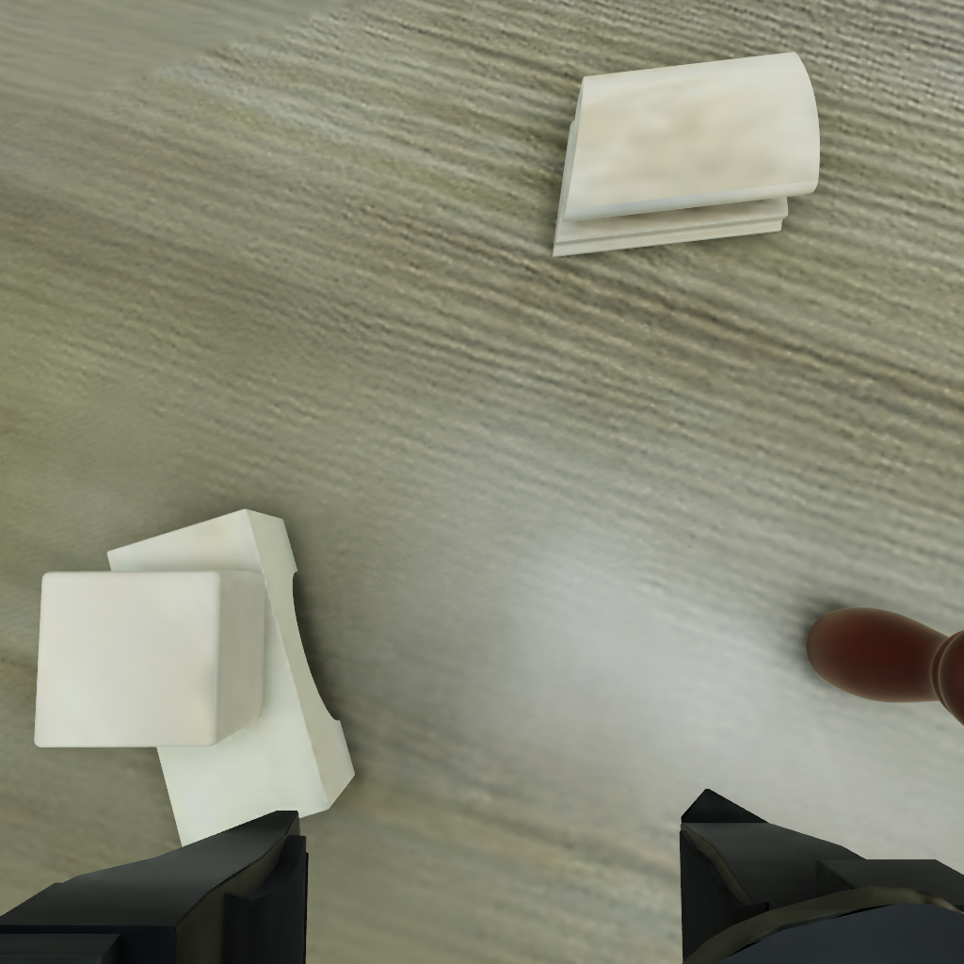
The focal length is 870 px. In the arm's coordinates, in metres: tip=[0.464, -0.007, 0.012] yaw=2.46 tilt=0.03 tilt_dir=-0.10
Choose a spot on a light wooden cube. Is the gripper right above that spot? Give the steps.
Light wooden cube: pixel (106, 626)
Going straight down, the gripper lands at: (496, 757)
Offset right in the picture ≈ -0.062 m
Offset up in the picture ≈ 0.032 m
Picture right, in the arm's axes = (cos(yaw), sin(yaw)) = (cos(2.46), sin(2.46)) = (-0.777, 0.630)
Picture up, in the arm's axes = (-sin(yaw), cos(yaw)) = (-0.630, -0.777)
Move = offset right · picture right + offset up · picture up = -0.062 · (-0.777, 0.630) + 0.032 · (-0.630, -0.777) = (0.028, -0.064) m
Goal = tip + move = (0.464, -0.007) + (0.028, -0.064) = (0.492, -0.071) m
Length of the move = √(0.028² + (-0.064)²) = 0.070 m
Lined up (within 0.02 m)? 0.070 ≥ 0.02, so no
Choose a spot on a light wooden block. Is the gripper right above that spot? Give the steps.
Light wooden block: pixel (763, 125)
Going straight down, the gripper lands at: (496, 757)
Offset right in the picture ≈ 0.056 m
Offset up in the picture ≈ 0.133 m
Picture right, in the arm's axes = (cos(yaw), sin(yaw)) = (cos(2.46), sin(2.46)) = (-0.777, 0.630)
Picture up, in the arm's axes = (-sin(yaw), cos(yaw)) = (-0.630, -0.777)
Move = offset right · picture right + offset up · picture up = 0.056 · (-0.777, 0.630) + 0.133 · (-0.630, -0.777) = (-0.127, -0.068) m
Goal = tip + move = (0.464, -0.007) + (-0.127, -0.068) = (0.337, -0.075) m
Length of the move = √((-0.127)² + (-0.068)²) = 0.144 m
Lined up (within 0.02 m)? 0.144 ≥ 0.02, so no
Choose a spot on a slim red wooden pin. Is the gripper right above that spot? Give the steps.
Slim red wooden pin: pixel (910, 663)
Going straight down, the gripper lands at: (496, 757)
Offset right in the picture ≈ 0.073 m
Offset up in the picture ≈ 0.026 m
Picture right, in the arm's axes = (cos(yaw), sin(yaw)) = (cos(2.46), sin(2.46)) = (-0.777, 0.630)
Picture up, in the arm's axes = (-sin(yaw), cos(yaw)) = (-0.630, -0.777)
Move = offset right · picture right + offset up · picture up = 0.073 · (-0.777, 0.630) + 0.026 · (-0.630, -0.777) = (-0.073, 0.026) m
Goal = tip + move = (0.464, -0.007) + (-0.073, 0.026) = (0.391, 0.019) m
Length of the move = √((-0.073)² + 0.026²) = 0.077 m
Lined up (within 0.02 m)? 0.077 ≥ 0.02, so no
